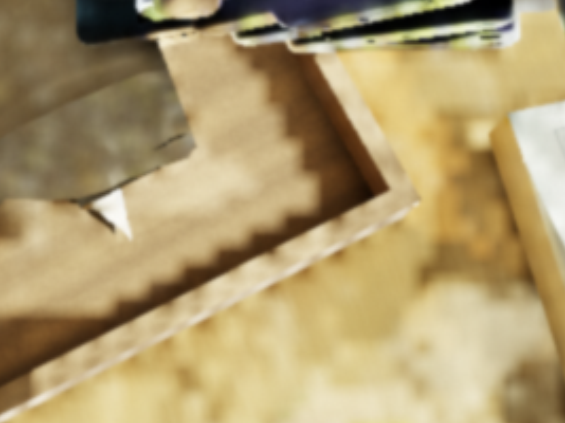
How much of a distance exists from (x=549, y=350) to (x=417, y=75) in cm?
11.3

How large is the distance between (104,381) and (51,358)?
0.069ft

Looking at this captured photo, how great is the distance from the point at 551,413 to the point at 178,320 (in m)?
0.14

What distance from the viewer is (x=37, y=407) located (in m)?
0.35

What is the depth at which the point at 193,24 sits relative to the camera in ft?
0.80

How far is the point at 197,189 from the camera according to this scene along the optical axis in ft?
1.23

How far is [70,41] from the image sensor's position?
0.902 ft

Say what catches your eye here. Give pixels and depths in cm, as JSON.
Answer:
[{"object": "wooden tray", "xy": [390, 208], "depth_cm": 36.6}]

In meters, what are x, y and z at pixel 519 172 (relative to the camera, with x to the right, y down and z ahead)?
(0.084, -0.014, 0.387)

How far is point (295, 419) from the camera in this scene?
1.207ft

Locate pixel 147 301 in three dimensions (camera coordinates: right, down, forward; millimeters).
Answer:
(-47, 31, 362)

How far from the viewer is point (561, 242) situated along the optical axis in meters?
0.38

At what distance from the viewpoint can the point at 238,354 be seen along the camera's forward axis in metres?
0.37

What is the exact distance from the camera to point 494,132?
0.40 m
